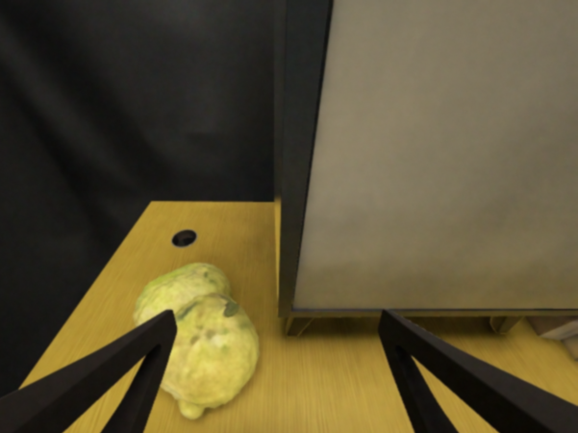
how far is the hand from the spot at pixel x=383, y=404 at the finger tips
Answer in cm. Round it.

32 cm.

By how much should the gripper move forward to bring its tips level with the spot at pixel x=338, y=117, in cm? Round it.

4 cm.

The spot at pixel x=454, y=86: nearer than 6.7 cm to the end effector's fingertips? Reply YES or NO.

NO.

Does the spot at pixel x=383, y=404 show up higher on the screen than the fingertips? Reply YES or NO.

NO.

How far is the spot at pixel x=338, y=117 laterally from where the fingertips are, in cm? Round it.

3 cm right.

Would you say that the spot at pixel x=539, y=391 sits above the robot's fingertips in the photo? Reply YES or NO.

NO.

